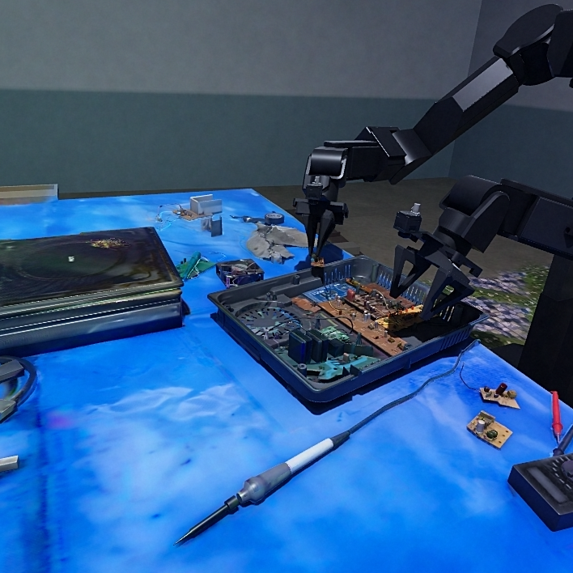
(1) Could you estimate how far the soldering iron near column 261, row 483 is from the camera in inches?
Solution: 17.9 in
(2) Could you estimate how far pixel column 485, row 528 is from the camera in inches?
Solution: 17.2 in
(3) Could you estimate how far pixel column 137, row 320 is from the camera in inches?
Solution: 28.1 in
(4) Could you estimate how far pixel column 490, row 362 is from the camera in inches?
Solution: 27.4 in
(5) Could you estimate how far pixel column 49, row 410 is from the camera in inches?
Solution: 22.3 in
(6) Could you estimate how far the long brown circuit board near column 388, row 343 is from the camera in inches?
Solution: 27.9 in
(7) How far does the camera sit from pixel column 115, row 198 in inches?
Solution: 57.1 in
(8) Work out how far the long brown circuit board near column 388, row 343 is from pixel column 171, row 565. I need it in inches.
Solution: 17.1 in
